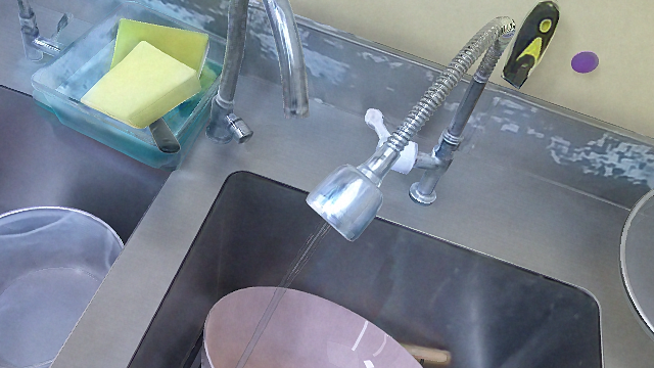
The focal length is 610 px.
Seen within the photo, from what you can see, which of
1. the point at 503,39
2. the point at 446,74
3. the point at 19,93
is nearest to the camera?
the point at 446,74

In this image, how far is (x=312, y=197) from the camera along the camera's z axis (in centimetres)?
43.6

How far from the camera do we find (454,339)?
85.1 cm

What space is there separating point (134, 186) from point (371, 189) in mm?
460

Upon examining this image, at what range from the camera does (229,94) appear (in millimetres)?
686

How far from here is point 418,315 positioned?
833 mm

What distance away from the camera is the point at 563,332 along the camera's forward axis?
76.5 centimetres

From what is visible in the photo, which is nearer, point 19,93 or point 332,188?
point 332,188

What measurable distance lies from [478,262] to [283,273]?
267 millimetres

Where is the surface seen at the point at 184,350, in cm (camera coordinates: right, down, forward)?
(-18.1, 21.1, 78.0)

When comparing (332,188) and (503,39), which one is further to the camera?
(503,39)

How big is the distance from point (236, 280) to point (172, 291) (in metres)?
0.264

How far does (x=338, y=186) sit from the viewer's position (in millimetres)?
430

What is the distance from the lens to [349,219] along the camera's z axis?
0.427 metres

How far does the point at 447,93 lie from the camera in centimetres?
46.1

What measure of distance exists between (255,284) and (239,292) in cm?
10.5

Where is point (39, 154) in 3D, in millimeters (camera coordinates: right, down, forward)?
(-375, -38, 800)

